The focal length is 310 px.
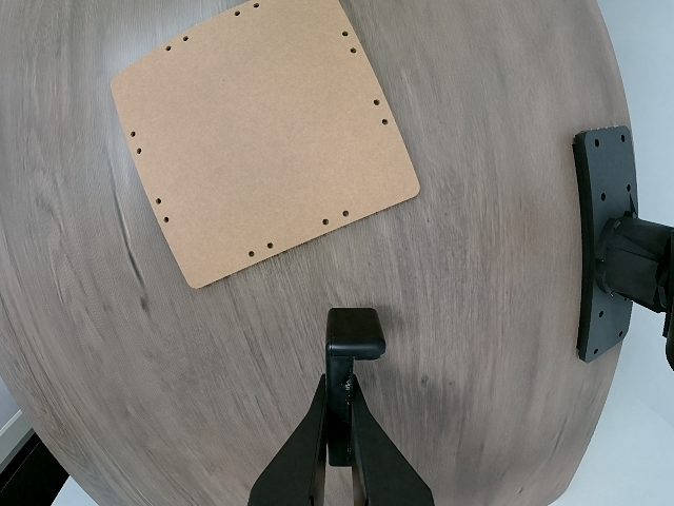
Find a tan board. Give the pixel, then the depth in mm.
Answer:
(226, 186), 160 mm

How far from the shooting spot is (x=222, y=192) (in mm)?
161

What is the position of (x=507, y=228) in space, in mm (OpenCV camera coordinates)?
(112, -16, 182)

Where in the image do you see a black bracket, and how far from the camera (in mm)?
(360, 331), 124 mm

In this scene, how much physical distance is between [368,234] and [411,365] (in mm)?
97

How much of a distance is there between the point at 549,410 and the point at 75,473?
565 millimetres

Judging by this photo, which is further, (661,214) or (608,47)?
(661,214)

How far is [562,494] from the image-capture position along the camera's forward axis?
1.029 ft

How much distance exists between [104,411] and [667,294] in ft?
1.474

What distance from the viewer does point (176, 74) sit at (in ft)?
0.465

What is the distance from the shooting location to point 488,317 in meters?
0.197

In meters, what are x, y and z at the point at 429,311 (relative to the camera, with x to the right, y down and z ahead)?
(0.060, 0.038, 0.191)

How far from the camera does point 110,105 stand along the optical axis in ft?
0.471

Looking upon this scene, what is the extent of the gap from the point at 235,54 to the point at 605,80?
0.933ft

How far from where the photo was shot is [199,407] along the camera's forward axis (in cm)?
19.8

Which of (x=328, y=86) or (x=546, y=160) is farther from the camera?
(x=546, y=160)

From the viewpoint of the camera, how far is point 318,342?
190mm

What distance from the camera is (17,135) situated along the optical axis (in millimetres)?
135
